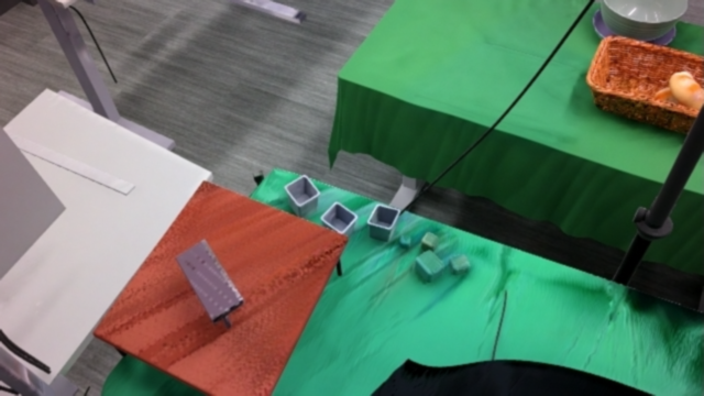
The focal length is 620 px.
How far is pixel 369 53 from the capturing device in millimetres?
1579

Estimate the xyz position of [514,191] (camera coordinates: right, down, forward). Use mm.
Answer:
(395, -15, 1503)

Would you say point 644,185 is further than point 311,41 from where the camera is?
No

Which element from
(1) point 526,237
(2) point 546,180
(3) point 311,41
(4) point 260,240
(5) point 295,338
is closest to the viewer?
(5) point 295,338

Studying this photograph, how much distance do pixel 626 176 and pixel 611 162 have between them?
0.142 ft

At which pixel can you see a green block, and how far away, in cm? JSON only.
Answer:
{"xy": [425, 263], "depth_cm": 102.8}

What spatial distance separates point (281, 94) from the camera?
8.323 ft

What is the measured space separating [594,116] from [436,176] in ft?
1.32

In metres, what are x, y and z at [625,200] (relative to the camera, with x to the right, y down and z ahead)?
(0.601, 0.006, 1.356)

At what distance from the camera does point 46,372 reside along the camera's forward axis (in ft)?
3.28

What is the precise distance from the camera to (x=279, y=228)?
1.03 metres

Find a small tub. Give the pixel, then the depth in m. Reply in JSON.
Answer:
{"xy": [307, 193], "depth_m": 1.163}

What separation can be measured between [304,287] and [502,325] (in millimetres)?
322

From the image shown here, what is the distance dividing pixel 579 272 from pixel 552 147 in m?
0.39

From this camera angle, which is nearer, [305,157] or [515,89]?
[515,89]

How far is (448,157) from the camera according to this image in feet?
5.01

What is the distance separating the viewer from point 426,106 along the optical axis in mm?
1449

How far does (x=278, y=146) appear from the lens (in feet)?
7.71

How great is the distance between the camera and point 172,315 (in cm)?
93.1
